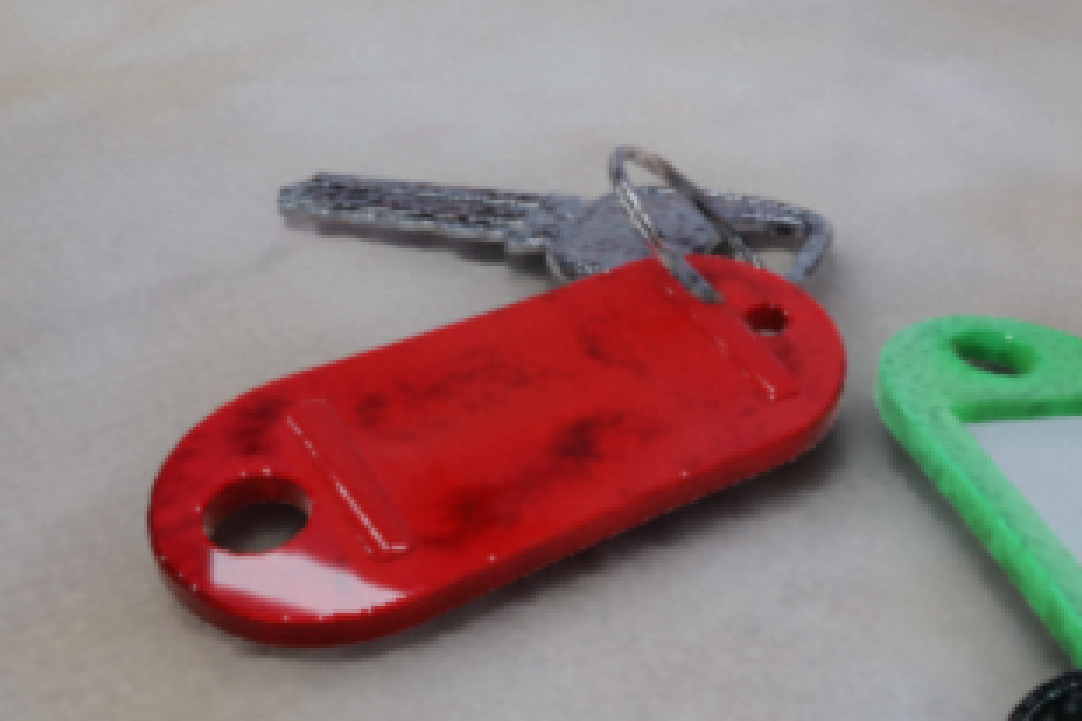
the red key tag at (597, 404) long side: 48 millimetres
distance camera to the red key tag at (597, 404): 105 millimetres
